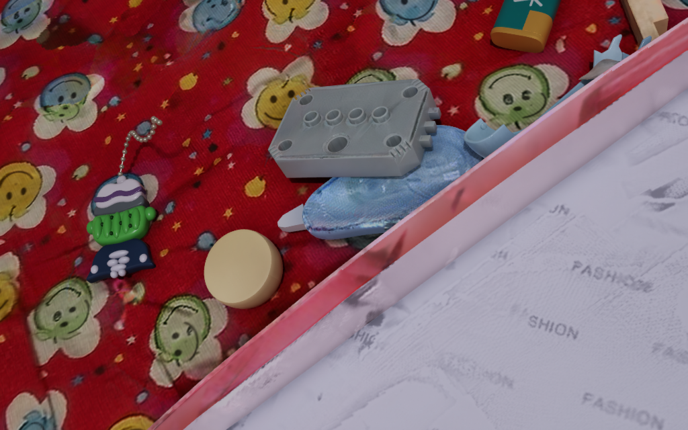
Camera distance of the cartoon keychain @ (132, 214) (millimeters)?
Answer:
301 millimetres
Compute the depth of the grey plastic block @ (304, 140) in camera coordinates. In millimeters, please.
Answer:
277 millimetres
At what distance from the camera does the spot at (11, 177) appear (millimeters)?
Answer:
340 millimetres
which one closer to camera, the spot at (276, 422) or the spot at (85, 84)?
Answer:
the spot at (276, 422)
Looking at this photo, what's the depth of the spot at (24, 363) (millimeters)?
Answer:
288 millimetres
How far is the spot at (11, 177) from the cartoon keychain @ (132, 214) (millimeters)?
Answer:
83 millimetres
Checking: how far is the spot at (592, 84) from my camera right now (millimeters)?
Answer:
233 millimetres
Where along the depth axis is the spot at (346, 398), counting from the camera (millimeters)?
Answer:
245 millimetres
